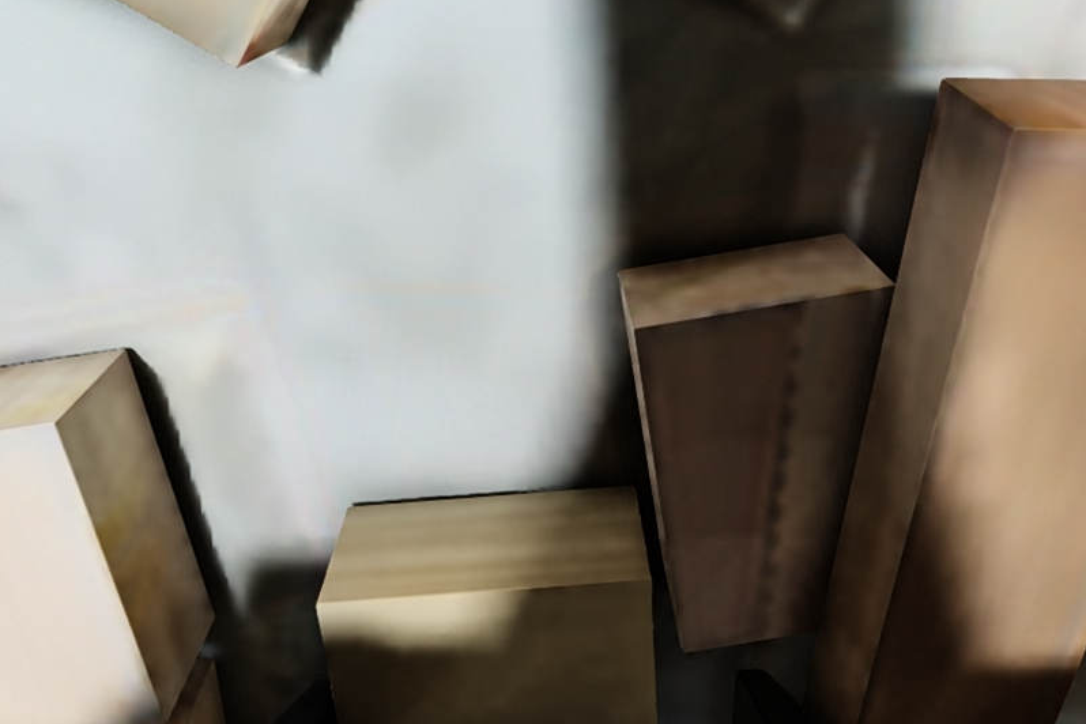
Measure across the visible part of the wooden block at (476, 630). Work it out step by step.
True size ~ 3.0 cm
Edges: (322, 643), (653, 616)
Size in pixels = sqrt((653 - 322)**2 + (643 - 616)**2) = 332 px
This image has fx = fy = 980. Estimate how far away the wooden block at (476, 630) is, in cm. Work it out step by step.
Depth = focal length * true size / size in pixels = 980 * 3.0 / 332 = 8.9 cm
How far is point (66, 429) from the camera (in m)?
0.081
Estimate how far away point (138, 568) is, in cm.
8.9
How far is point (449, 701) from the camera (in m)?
0.090
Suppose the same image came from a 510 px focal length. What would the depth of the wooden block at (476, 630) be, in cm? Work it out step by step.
Depth = focal length * true size / size in pixels = 510 * 3.0 / 332 = 4.6 cm
